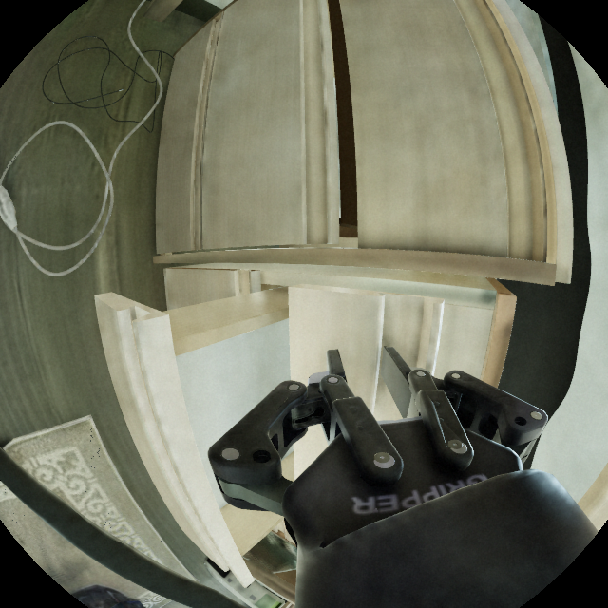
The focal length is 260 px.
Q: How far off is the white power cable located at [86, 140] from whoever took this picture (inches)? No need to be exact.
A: 13 in
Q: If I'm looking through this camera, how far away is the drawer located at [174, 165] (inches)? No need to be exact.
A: 18 in
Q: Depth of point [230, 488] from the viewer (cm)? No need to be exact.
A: 7 cm
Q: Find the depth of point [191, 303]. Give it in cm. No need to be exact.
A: 48 cm
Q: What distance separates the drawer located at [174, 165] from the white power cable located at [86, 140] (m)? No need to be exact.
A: 0.24 m
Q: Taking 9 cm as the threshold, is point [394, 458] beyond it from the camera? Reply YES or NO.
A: NO
